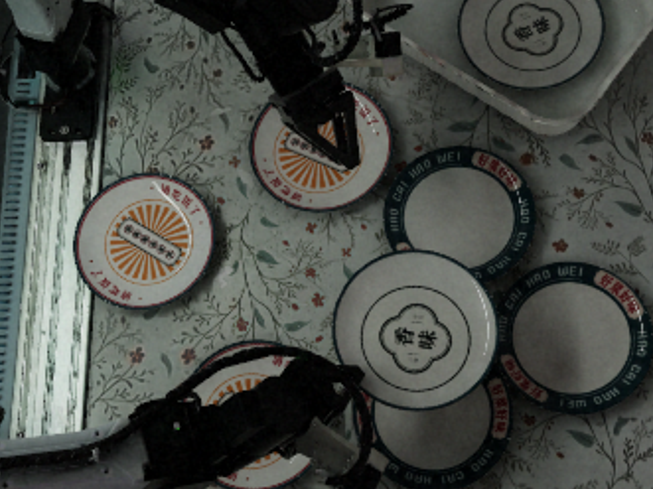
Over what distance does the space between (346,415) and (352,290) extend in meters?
0.162

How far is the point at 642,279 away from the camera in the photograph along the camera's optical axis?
1.328m

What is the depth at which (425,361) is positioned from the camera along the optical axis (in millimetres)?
1218

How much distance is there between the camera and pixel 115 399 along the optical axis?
1.332m

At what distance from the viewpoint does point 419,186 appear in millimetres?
1381

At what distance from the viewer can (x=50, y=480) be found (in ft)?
3.055

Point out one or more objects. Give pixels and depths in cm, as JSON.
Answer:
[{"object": "white plate", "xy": [419, 318], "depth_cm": 123.3}]

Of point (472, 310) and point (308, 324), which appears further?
point (308, 324)

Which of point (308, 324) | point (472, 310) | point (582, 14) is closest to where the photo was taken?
point (472, 310)

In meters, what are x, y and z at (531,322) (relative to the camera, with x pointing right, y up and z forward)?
(0.236, -0.090, 1.315)

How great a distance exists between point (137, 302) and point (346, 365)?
30.3 cm

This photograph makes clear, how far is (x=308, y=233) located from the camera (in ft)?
4.531

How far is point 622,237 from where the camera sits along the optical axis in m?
1.347

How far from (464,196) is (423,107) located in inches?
5.21

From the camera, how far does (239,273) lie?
4.500 ft

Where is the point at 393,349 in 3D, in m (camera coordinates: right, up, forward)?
(0.072, -0.114, 1.222)

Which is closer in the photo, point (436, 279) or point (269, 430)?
point (269, 430)

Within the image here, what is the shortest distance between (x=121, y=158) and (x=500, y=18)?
1.679 feet
